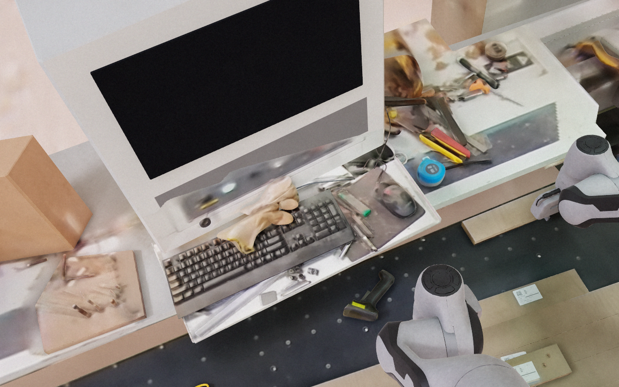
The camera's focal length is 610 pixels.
**Question:** How distant is the cream work glove seen at column 263, row 213 from the surface at column 426, row 172?
**Answer:** 0.44 m.

**Question:** How far is the surface at column 229, row 266 to the flat light-brown board seen at column 89, row 289?
**Answer:** 0.38 m.

**Question:** I'm checking: the cream work glove seen at column 263, row 213 further than 0.7 m from the camera? True or false?
**Answer:** True.

**Question:** Please verify whether the lens is less than 1 m from the long tan board seen at column 543, row 328. True or false?
**Answer:** False.

**Question:** Along the viewing direction, how far away is the surface at column 418, row 216?
**Answer:** 1.43 m.

